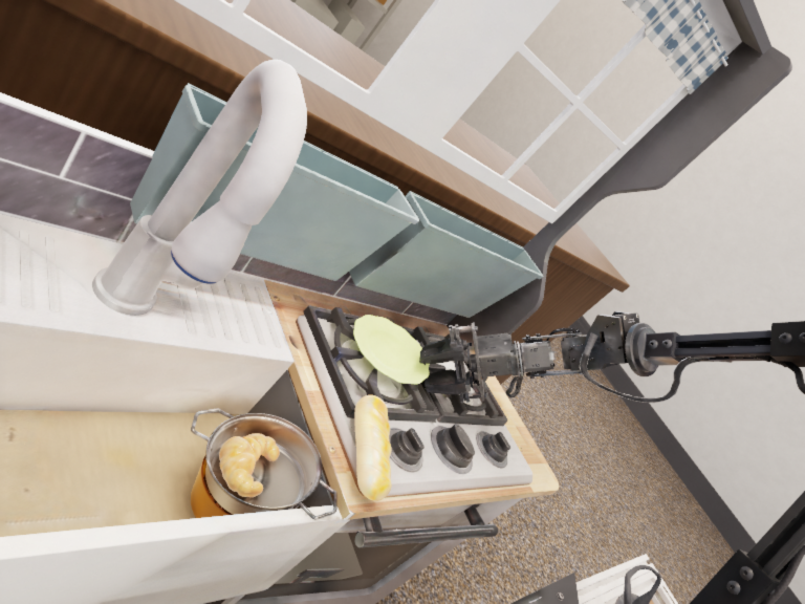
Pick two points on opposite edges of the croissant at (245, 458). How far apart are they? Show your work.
Actual size ≈ 5.7 cm
Edges: (231, 490), (258, 433)
Size in the image = √((258 − 231)² + (490 − 433)²) = 63 px
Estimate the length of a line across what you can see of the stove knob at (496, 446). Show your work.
Actual size ≈ 3.4 cm
Edges: (489, 434), (505, 460)
Size in the image = √((505 − 489)² + (460 − 434)²) = 31 px
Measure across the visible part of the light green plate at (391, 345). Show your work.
Actual size ≈ 9.8 cm
Edges: (359, 317), (422, 380)
Size in the image = √((422 − 359)² + (380 − 317)²) = 89 px
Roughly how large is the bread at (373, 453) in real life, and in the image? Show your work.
Actual size ≈ 9.8 cm
Edges: (372, 395), (375, 500)
Size in the image = √((375 − 372)² + (500 − 395)²) = 105 px
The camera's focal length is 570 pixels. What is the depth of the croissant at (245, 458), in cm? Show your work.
Depth = focal length × actual size / size in the image = 570 × 5.7 / 63 = 51.6 cm
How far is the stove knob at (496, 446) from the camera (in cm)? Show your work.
Depth = focal length × actual size / size in the image = 570 × 3.4 / 31 = 62.5 cm
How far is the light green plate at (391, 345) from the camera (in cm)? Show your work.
Depth = focal length × actual size / size in the image = 570 × 9.8 / 89 = 62.8 cm
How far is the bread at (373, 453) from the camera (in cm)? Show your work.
Depth = focal length × actual size / size in the image = 570 × 9.8 / 105 = 53.2 cm
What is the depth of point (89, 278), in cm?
46.9
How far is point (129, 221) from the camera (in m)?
0.509
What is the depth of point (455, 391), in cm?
64.1
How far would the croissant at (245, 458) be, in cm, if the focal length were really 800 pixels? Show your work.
Depth = focal length × actual size / size in the image = 800 × 5.7 / 63 = 72.4 cm
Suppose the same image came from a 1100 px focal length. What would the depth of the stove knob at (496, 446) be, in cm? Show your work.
Depth = focal length × actual size / size in the image = 1100 × 3.4 / 31 = 120.6 cm
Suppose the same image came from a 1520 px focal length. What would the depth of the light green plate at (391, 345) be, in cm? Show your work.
Depth = focal length × actual size / size in the image = 1520 × 9.8 / 89 = 167.4 cm
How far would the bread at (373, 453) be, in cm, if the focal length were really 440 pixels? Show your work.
Depth = focal length × actual size / size in the image = 440 × 9.8 / 105 = 41.1 cm
